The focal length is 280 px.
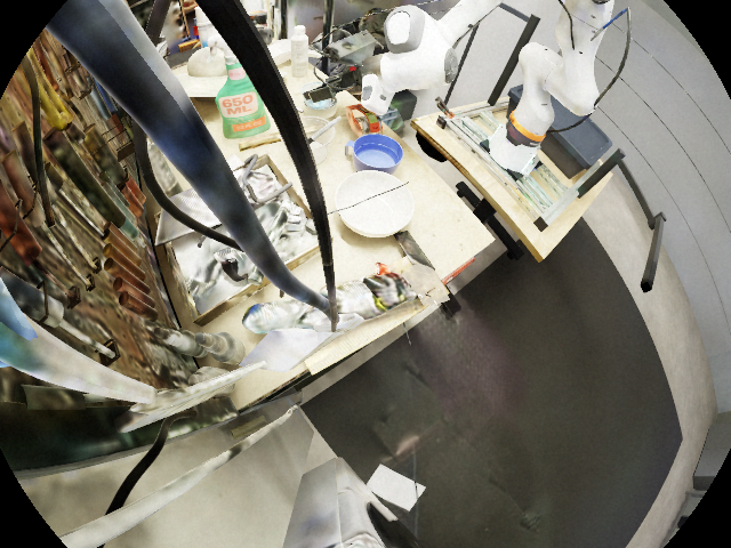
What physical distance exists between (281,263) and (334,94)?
0.568 meters

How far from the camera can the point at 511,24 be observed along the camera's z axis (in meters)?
1.241

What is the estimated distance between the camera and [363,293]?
0.434 m

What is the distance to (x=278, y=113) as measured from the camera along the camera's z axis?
3.0 centimetres

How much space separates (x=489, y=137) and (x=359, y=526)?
1.168 meters

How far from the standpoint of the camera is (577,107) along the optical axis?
1.455 feet

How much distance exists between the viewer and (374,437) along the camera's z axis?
119.7 cm

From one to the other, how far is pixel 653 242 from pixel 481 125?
0.734 meters

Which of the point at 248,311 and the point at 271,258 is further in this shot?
the point at 248,311

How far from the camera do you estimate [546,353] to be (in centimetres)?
144.5

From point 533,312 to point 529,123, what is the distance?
4.260 feet

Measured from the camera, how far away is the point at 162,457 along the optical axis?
19.1 cm

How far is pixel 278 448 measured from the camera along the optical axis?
1.856ft

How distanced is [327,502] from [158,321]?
29.72 inches

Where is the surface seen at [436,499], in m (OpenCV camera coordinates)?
(0.374, 1.182, 1.094)

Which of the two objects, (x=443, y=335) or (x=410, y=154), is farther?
(x=443, y=335)

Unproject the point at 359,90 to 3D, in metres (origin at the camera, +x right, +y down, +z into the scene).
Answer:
(-0.013, -0.384, 0.497)

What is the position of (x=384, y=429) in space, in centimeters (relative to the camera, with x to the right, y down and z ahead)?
(9.2, 76.2, 121.6)

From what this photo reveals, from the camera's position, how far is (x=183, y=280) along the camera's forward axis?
42.8cm

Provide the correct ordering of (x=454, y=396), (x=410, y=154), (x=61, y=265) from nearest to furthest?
(x=61, y=265) < (x=410, y=154) < (x=454, y=396)

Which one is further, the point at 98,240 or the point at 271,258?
the point at 98,240

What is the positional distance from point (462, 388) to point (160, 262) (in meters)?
1.416

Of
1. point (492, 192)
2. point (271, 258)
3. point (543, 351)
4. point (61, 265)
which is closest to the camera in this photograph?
point (271, 258)
